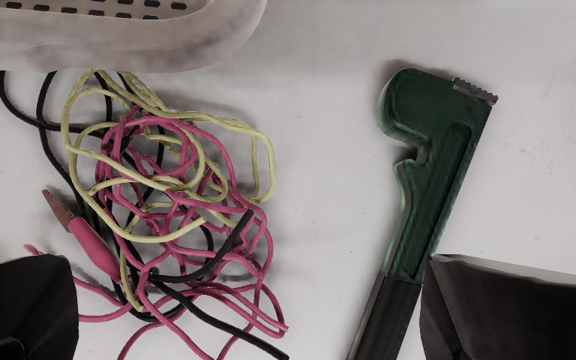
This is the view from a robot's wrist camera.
Input: How far is the black cable at (x=184, y=303) from where the picture was taken?
Output: Roughly 199 millimeters
Input: How far is the yellow cable at (x=188, y=114) from where the picture was taken?
Output: Roughly 197 millimeters
Input: How far is the green pipe wrench at (x=427, y=127) from where the picture was taken?
Output: Roughly 250 millimeters
Input: How far is the spot at (x=78, y=115) from where the picture was taken?
Output: Roughly 259 millimeters
